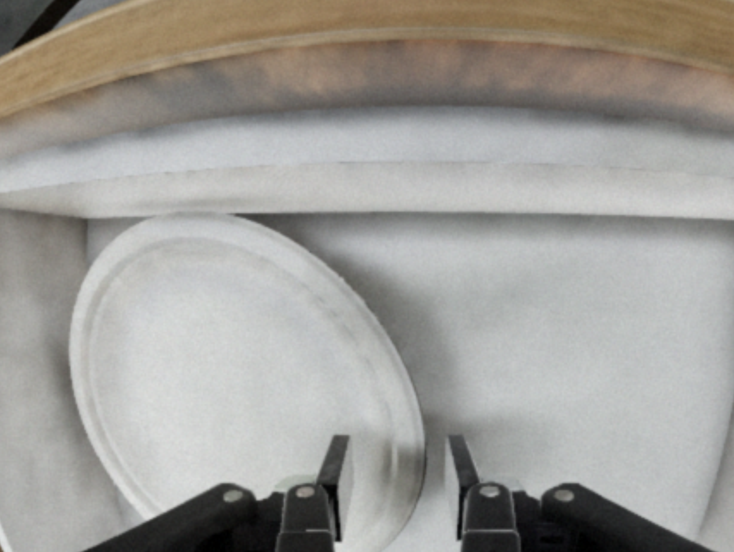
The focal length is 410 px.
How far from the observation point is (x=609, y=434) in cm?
16.4

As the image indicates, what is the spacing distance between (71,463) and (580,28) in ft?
0.923

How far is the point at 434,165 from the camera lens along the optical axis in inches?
3.28

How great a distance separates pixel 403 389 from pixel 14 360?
0.187 m

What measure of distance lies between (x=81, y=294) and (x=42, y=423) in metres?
0.080

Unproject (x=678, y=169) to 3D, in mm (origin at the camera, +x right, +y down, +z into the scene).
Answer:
(70, -23, 71)

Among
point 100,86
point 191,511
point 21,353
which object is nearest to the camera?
point 100,86

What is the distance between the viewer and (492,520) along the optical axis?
8.0 cm

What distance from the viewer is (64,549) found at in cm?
15.3

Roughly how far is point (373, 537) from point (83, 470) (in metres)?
0.175

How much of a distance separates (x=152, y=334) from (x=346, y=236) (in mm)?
103

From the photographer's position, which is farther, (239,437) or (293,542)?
(239,437)

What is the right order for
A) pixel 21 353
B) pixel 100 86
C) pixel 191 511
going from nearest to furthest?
pixel 100 86, pixel 191 511, pixel 21 353

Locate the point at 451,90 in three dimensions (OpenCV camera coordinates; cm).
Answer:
(1.6, -3.5, 7.0)

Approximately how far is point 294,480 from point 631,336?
0.156 metres

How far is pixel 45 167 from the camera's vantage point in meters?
0.096

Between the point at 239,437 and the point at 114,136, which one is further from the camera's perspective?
the point at 239,437

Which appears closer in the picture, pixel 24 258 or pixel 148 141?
pixel 148 141

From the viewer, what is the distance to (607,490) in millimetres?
165

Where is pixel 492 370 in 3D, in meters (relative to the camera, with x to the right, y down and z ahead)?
(0.055, 0.042, 0.172)

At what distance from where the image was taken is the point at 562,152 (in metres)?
0.075

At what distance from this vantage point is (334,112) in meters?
0.082

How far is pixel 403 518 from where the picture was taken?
142mm
